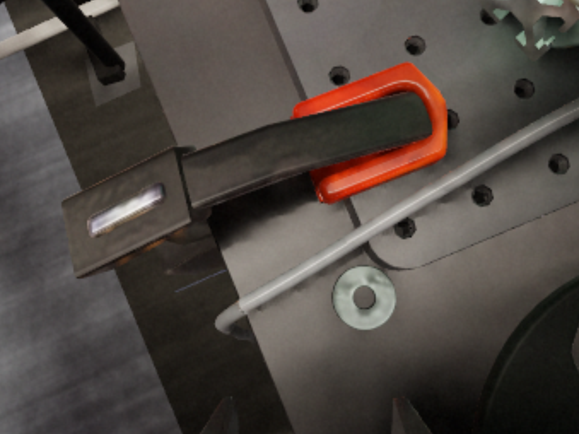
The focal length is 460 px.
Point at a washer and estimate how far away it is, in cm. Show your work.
Pixel: (354, 281)
Edges: (331, 297), (396, 297)
Size in the image = 396 - 331 = 65 px
True size ≈ 2.0 cm
Depth = focal length * true size / size in the image = 460 * 2.0 / 65 = 14.2 cm
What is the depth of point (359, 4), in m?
0.144
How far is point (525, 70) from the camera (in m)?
0.143
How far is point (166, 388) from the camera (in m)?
0.975
